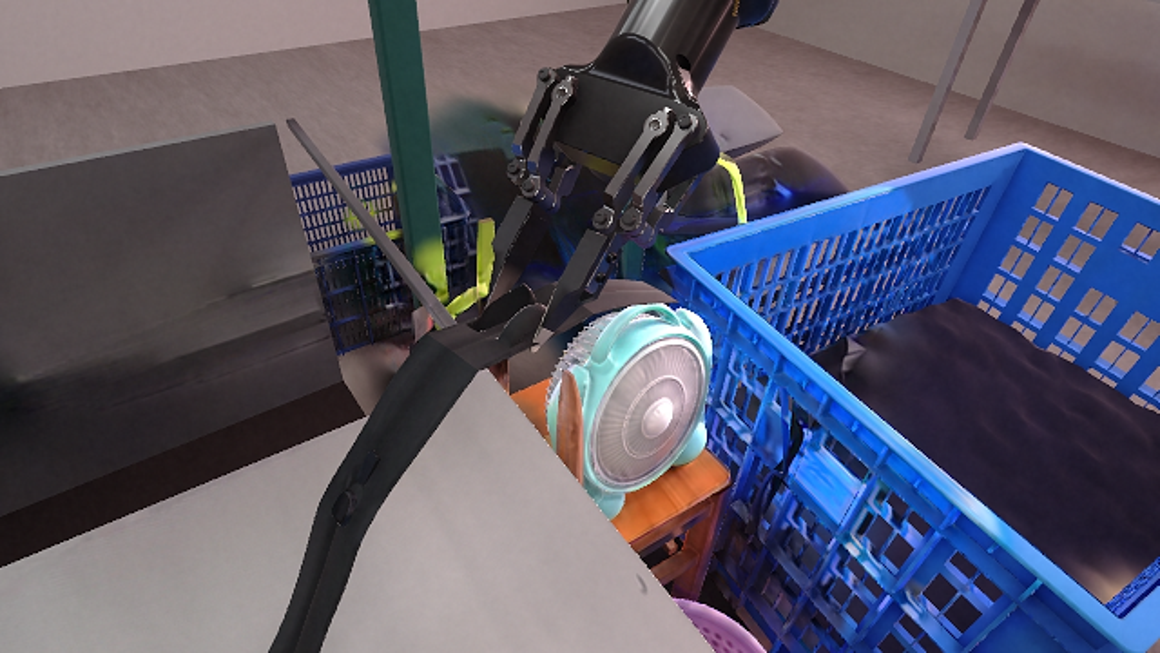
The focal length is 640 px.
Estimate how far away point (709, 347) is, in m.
0.79
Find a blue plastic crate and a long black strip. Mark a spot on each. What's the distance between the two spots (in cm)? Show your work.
Blue plastic crate: pixel (1044, 615), depth ≈ 57.6 cm
Long black strip: pixel (377, 472), depth ≈ 26.0 cm
Offset in the image plane ≈ 54.2 cm
Depth offset = 57.6 − 26.0 = 31.6 cm
Distance = √(offset in the image plane² + depth offset²) = √(54.2² + 31.6²) = 62.7 cm
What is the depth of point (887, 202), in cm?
111.8
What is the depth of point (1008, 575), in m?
0.60
